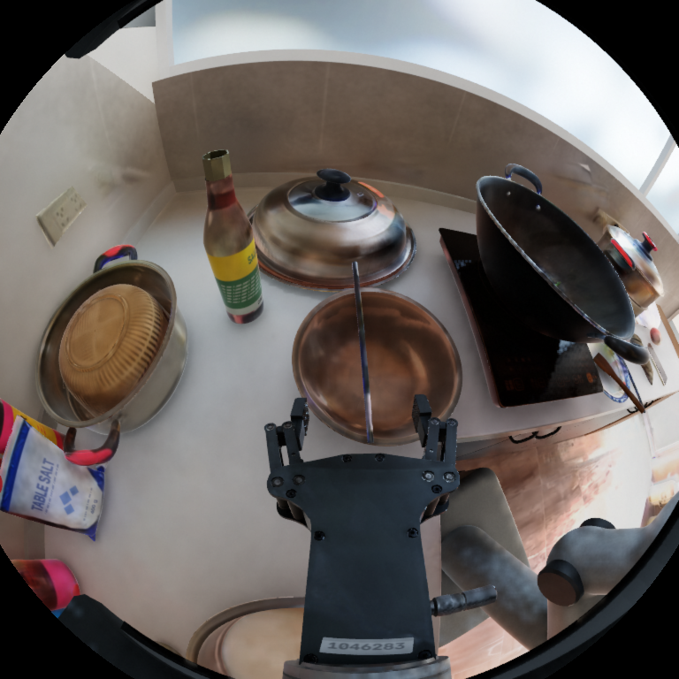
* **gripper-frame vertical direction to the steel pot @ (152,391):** down
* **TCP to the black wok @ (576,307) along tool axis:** 8 cm
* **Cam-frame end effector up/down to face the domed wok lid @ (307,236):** up
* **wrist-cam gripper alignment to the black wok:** right: 24 cm, up: 5 cm
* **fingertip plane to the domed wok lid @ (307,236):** 30 cm
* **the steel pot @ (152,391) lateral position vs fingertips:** left: 24 cm
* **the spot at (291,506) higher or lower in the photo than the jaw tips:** lower
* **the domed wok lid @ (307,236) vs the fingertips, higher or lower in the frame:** higher
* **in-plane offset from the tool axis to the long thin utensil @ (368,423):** right: 1 cm, down: 7 cm
